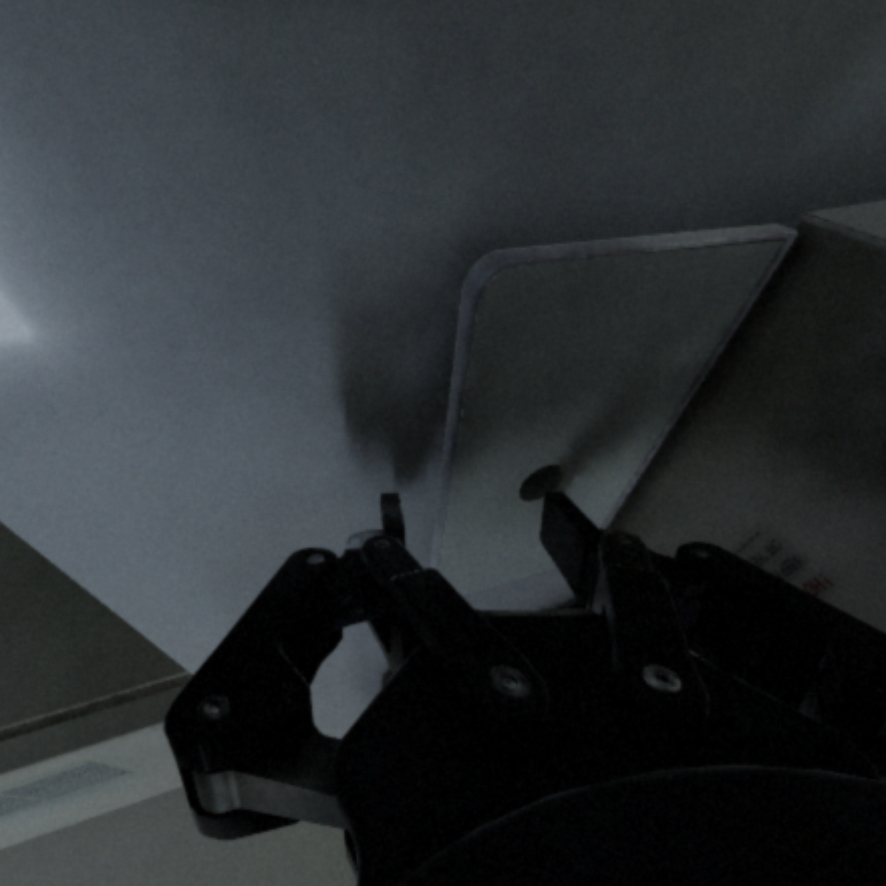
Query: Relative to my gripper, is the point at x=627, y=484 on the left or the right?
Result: Right
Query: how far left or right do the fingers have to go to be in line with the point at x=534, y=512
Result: Right: 3.3 cm
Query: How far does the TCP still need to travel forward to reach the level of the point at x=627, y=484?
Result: About 2.2 cm
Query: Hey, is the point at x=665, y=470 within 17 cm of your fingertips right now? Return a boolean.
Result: True
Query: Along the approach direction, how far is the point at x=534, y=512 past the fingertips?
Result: About 1.3 cm
